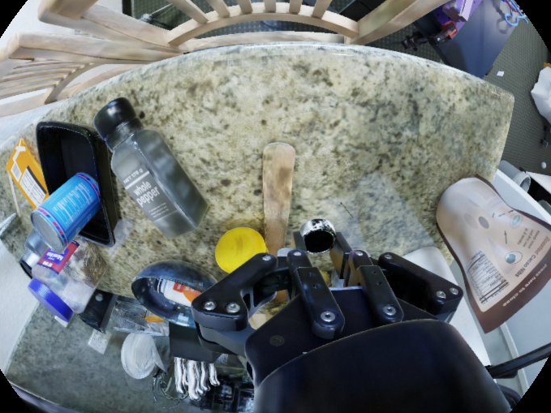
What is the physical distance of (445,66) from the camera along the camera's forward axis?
0.168m

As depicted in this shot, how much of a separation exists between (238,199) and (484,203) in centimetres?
33.1

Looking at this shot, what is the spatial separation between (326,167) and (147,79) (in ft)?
0.765

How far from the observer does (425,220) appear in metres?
0.291

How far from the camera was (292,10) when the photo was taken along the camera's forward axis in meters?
0.298

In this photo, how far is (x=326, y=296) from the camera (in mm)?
81

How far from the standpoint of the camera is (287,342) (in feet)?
0.216

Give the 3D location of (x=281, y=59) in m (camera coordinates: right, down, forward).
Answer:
(0.007, -0.144, 0.181)

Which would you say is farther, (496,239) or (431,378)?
(496,239)

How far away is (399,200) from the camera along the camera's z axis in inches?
10.66

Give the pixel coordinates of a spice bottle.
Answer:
(163, 174)

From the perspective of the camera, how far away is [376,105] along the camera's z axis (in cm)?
20.2

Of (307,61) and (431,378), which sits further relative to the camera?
(307,61)

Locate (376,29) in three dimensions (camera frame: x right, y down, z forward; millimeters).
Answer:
(173, -297, 255)

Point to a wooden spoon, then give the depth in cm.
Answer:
(280, 157), 23.4 cm

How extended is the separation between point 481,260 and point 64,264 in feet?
2.110

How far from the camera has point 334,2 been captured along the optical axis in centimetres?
72.5

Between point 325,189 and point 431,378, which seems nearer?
point 431,378

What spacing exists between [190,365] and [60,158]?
1.881 ft

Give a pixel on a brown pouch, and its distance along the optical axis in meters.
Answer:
(488, 244), 0.171 meters

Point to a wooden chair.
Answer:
(376, 27)
